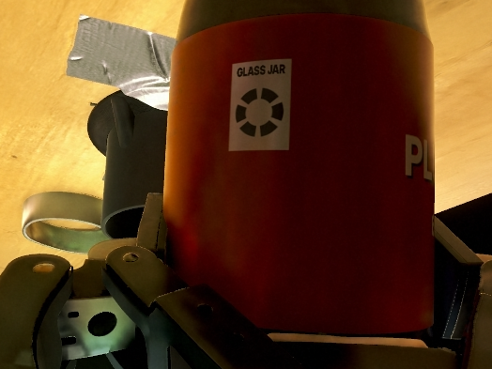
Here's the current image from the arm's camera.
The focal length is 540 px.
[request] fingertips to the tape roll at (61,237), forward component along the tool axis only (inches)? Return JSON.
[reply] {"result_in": 10.8}
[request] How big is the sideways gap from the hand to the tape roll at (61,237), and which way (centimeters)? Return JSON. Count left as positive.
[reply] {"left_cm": 13.8}
